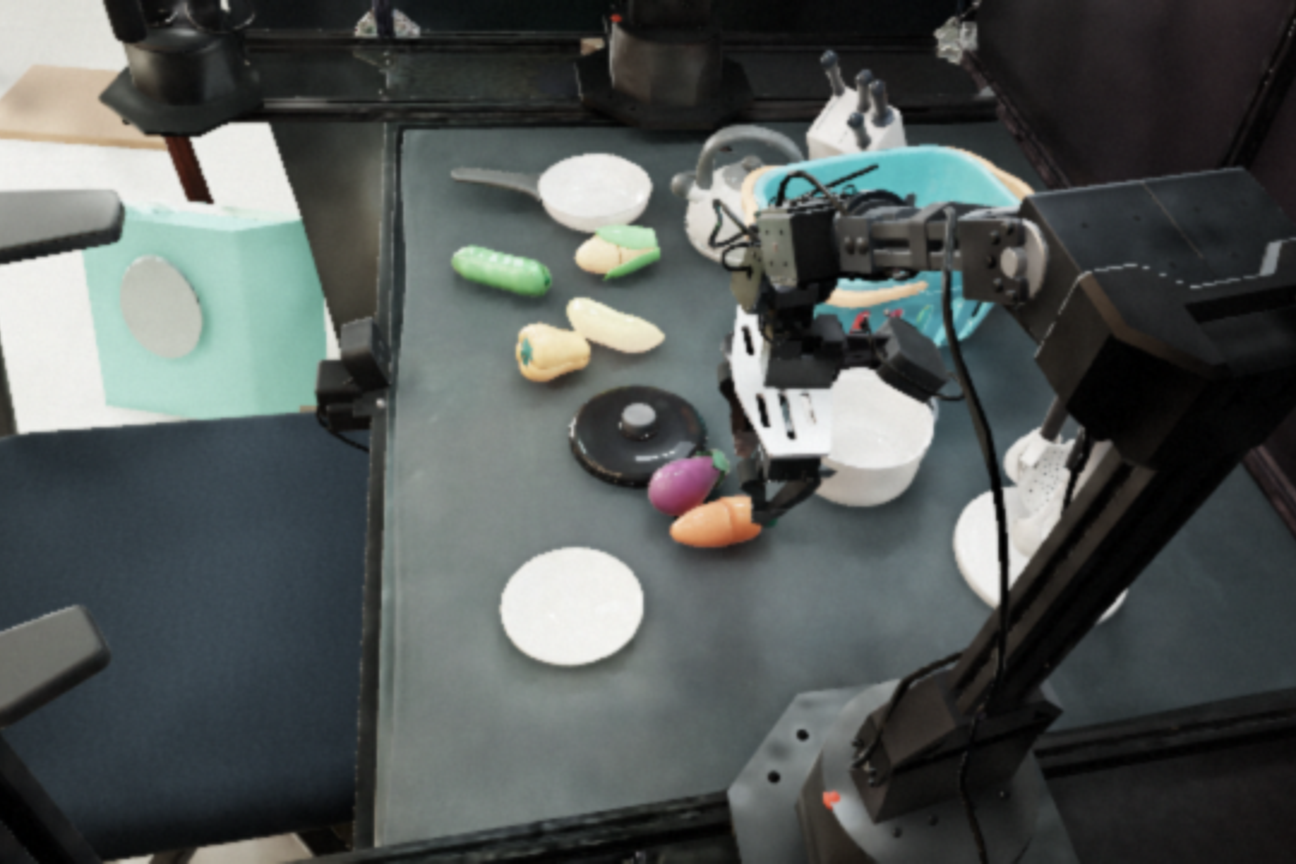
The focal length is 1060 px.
**In this picture, how far from the camera is the orange carrot?
(a) 1.569 meters
(b) 0.796 meters**
(b)

**I need the width of the white dish at x=536, y=610.
(a) 0.098 meters
(b) 0.025 meters
(c) 0.062 meters
(d) 0.040 meters**
(a)

**Which object lies further away from the lens, the green cucumber or the white dish at x=536, y=610?
(a) the white dish
(b) the green cucumber**
(b)

**Check which of the toy food at x=538, y=351 and the white frying pan is farther from the camera.
(a) the toy food
(b) the white frying pan**
(b)

